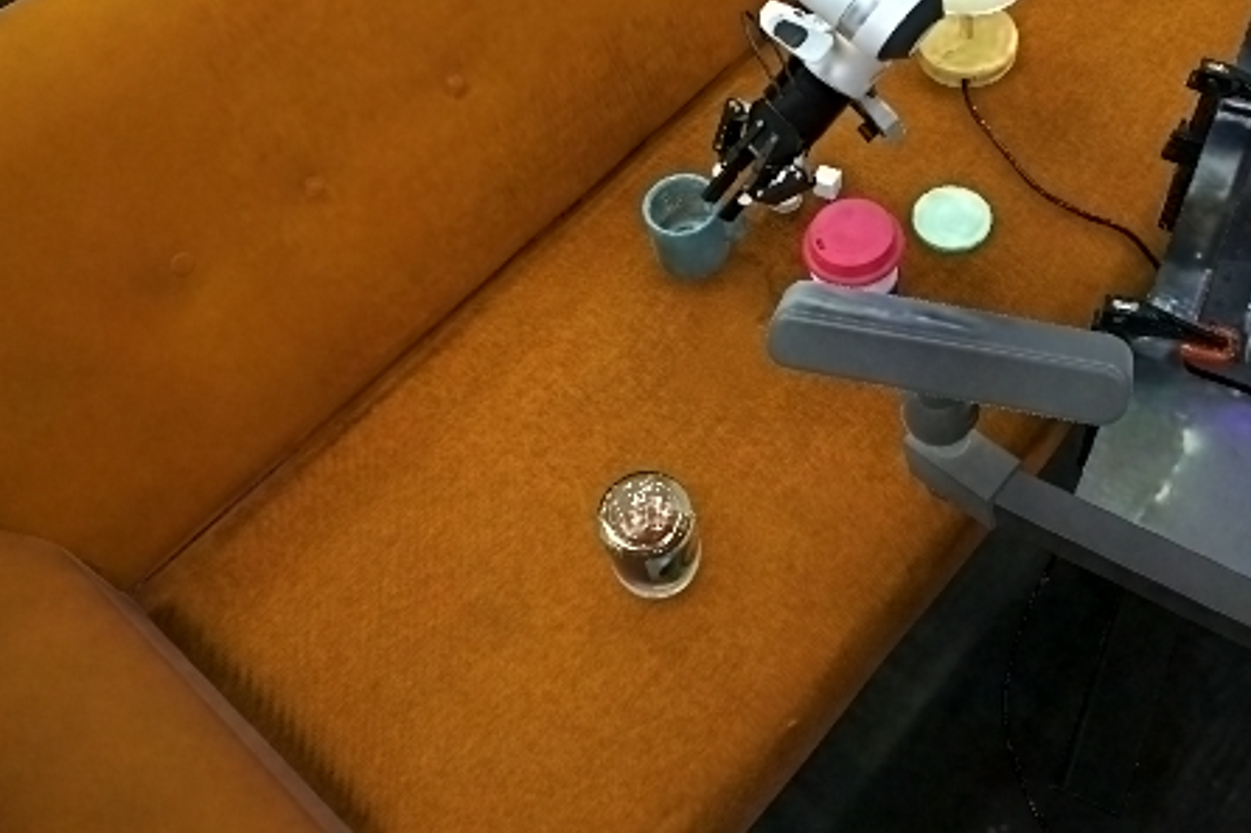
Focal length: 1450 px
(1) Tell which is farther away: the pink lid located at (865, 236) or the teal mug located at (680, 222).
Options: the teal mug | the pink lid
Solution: the teal mug
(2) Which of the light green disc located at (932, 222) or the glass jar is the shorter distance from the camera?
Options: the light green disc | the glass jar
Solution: the glass jar
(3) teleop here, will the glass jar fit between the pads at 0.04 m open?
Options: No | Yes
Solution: No
